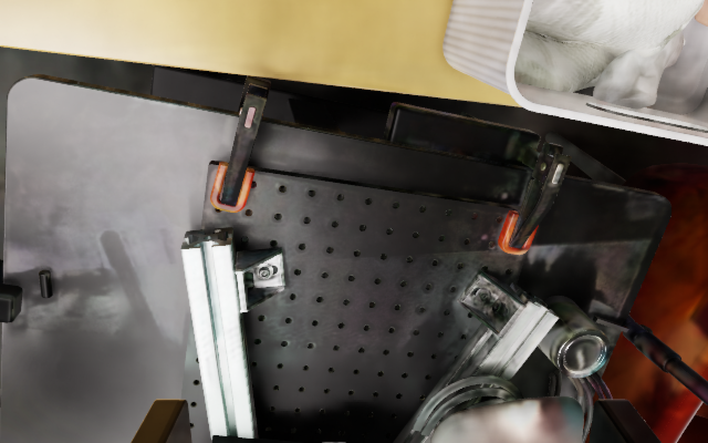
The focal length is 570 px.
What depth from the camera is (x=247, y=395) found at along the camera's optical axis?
507 mm

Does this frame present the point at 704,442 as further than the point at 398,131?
Yes

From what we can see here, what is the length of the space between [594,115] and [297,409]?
0.40m

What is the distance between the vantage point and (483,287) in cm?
54.5

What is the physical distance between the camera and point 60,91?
17.32 inches

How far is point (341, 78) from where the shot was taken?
0.48 meters

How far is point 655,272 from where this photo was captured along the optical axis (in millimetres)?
820

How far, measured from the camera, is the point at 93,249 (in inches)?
19.27

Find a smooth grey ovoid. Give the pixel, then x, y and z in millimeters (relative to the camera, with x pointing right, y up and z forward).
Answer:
[519,420], at (151, -181, 516)

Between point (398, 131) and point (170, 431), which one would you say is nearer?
point (170, 431)

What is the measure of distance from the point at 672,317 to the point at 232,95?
87.9 centimetres

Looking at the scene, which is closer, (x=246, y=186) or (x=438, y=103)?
(x=246, y=186)

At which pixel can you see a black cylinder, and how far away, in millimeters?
(43, 285), 484 millimeters

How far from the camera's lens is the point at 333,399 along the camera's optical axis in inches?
22.50

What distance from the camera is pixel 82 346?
52.0 cm

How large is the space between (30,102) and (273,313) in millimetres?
265

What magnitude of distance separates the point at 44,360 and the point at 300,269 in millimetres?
250

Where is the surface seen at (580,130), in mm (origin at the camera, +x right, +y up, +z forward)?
(544, 220, 1361)

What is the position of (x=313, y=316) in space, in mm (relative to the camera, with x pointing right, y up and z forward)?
(-38, -89, 533)
